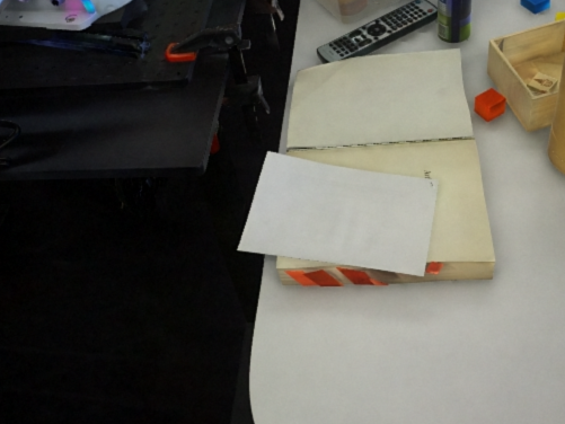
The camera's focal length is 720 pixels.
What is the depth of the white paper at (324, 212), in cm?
85.5
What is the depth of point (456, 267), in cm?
80.4
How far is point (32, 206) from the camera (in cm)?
206.2
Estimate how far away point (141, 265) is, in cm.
185.5
